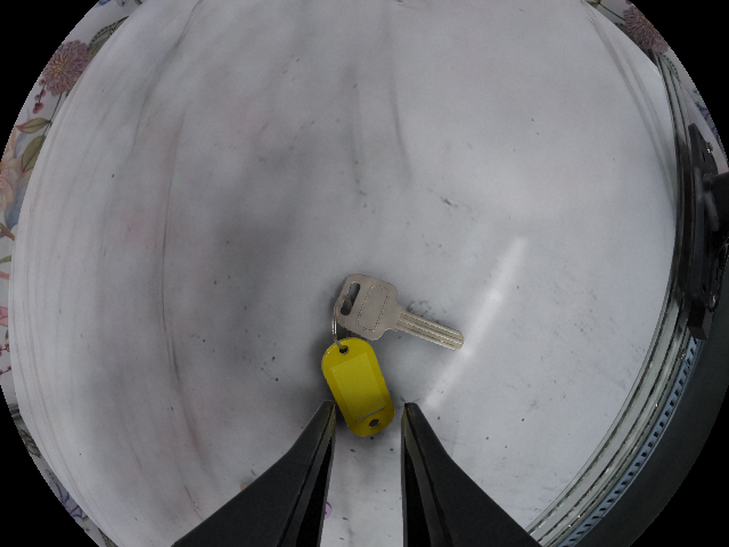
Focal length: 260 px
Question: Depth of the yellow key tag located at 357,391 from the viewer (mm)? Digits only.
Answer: 98

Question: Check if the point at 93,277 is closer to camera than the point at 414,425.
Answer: No.

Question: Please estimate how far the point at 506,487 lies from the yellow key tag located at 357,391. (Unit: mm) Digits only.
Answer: 120

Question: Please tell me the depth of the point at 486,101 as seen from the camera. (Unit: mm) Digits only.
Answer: 108

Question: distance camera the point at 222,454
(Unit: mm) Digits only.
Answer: 110

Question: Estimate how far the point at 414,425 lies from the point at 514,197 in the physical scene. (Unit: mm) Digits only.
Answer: 107

